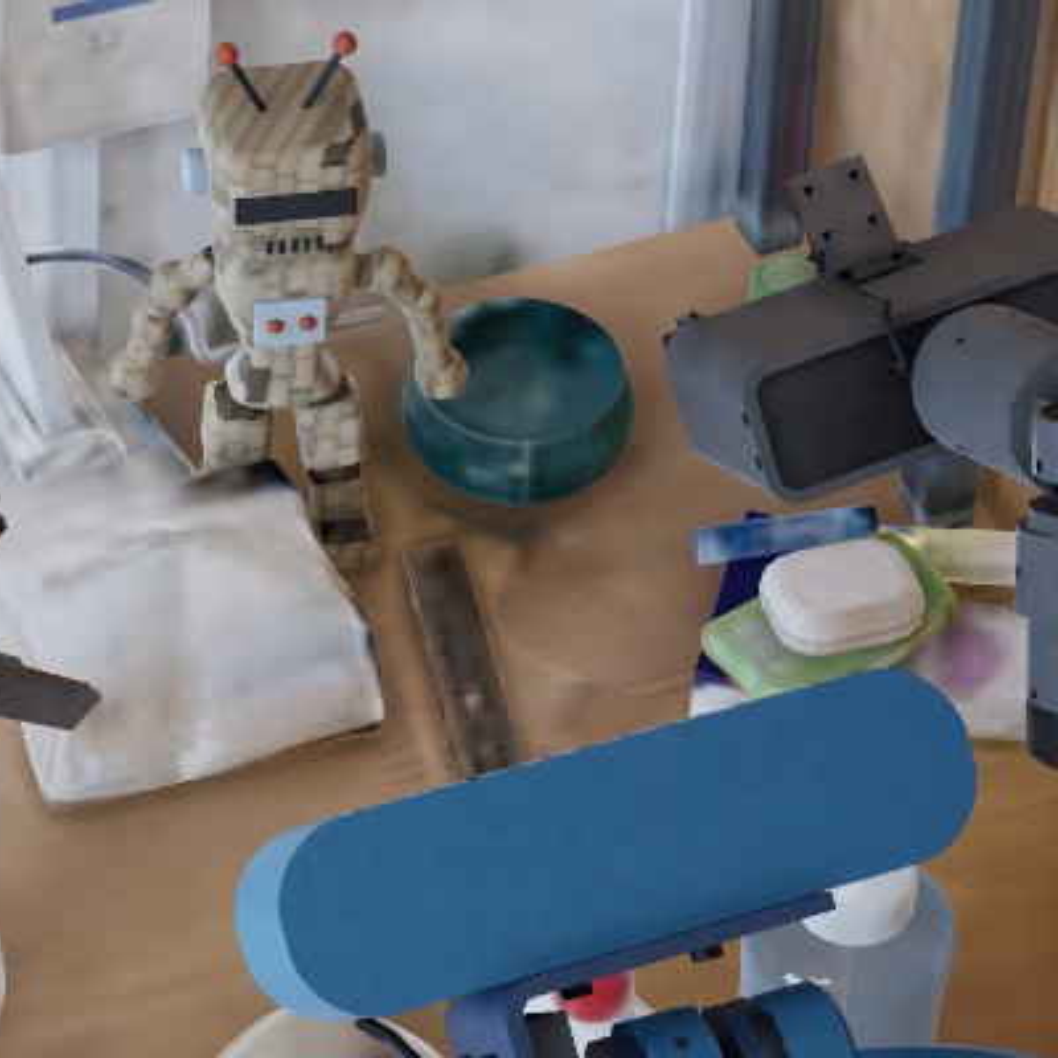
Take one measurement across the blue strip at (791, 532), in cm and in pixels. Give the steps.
True size: about 7.1 cm
Opposite edges: (693, 547), (877, 520)
Size in the image = sqrt((877 - 693)^2 + (547 - 520)^2) = 186 px
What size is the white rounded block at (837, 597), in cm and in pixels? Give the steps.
True size: about 5.7 cm
Opposite edges: (764, 612), (917, 582)
Size in the image = sqrt((917 - 764)^2 + (612 - 582)^2) = 156 px
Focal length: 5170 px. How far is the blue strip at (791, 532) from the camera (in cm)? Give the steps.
Depth = focal length * true size / size in the image = 5170 * 7.1 / 186 = 197.3 cm
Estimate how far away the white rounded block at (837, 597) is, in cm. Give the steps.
Depth = focal length * true size / size in the image = 5170 * 5.7 / 156 = 188.9 cm
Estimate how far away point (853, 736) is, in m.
1.088
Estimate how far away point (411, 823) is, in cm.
106.6
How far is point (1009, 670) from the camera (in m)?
1.909
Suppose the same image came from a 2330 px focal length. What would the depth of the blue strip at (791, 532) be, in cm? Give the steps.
Depth = focal length * true size / size in the image = 2330 * 7.1 / 186 = 88.9 cm
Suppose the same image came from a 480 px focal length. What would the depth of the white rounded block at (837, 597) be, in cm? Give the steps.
Depth = focal length * true size / size in the image = 480 * 5.7 / 156 = 17.5 cm
